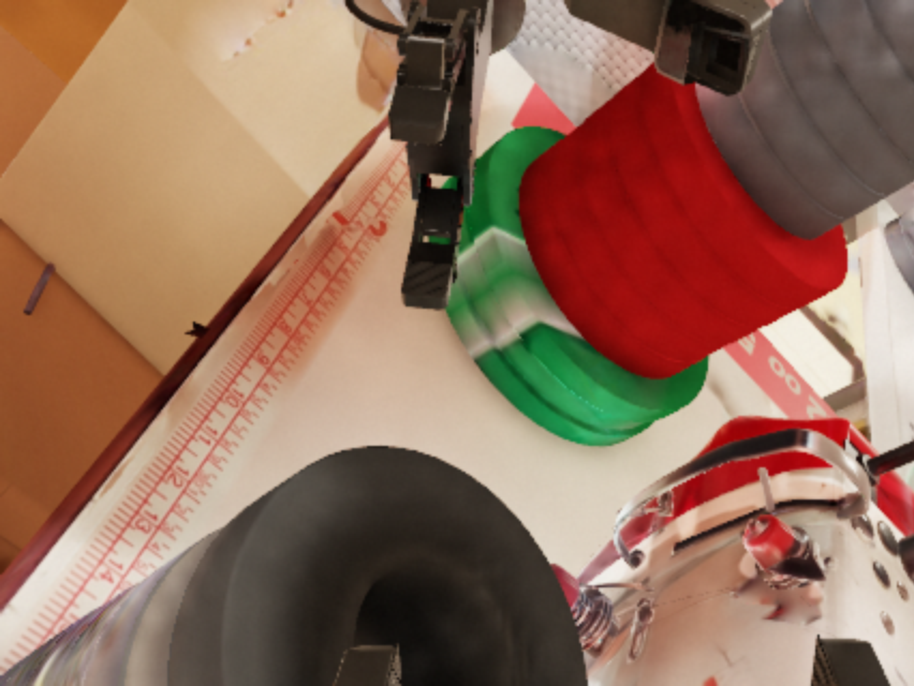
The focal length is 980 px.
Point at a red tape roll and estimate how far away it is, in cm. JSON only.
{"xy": [679, 273], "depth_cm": 53.6}
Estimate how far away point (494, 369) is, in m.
0.582
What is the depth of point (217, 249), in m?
1.196
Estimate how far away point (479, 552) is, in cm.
27.0
